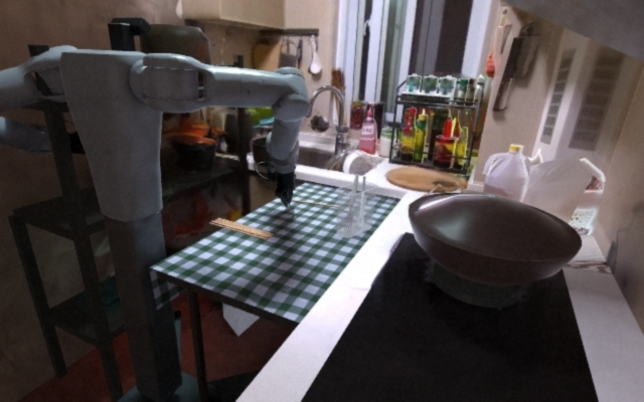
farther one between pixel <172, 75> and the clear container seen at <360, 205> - the clear container seen at <360, 205>
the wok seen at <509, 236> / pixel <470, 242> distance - 77 millimetres
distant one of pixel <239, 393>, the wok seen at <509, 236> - pixel <239, 393>
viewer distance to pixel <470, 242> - 714 millimetres
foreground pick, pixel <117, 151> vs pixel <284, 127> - pixel <117, 151>
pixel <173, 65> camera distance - 764 millimetres
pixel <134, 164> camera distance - 904 millimetres
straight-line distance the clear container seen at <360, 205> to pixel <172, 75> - 681 millimetres
